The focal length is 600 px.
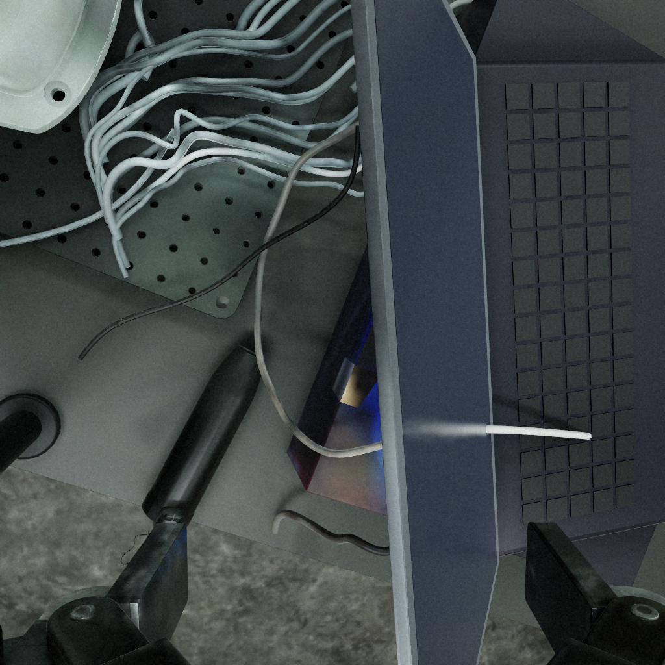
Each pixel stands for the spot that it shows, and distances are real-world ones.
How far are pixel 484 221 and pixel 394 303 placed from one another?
0.771 ft

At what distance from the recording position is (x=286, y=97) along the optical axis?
0.448 meters

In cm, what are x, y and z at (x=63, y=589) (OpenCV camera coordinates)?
(-63.9, 61.1, 142.9)

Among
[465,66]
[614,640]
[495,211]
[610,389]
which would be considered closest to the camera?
[614,640]

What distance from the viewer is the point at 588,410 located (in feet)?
1.408

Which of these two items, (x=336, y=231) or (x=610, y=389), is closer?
(x=610, y=389)

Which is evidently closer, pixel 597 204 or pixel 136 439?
pixel 597 204

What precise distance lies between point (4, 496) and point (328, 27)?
1322 mm

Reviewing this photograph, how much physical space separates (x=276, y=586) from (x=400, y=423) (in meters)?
1.523

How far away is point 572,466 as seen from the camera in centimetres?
43.1

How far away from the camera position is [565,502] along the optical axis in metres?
0.432

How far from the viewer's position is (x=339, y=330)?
49.9cm

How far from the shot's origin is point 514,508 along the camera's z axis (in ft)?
1.390

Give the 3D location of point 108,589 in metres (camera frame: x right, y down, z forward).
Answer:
(-0.047, 0.054, 0.125)

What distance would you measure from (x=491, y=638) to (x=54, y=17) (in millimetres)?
1865

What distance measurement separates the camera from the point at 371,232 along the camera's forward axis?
175 millimetres

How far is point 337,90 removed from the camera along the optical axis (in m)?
0.497
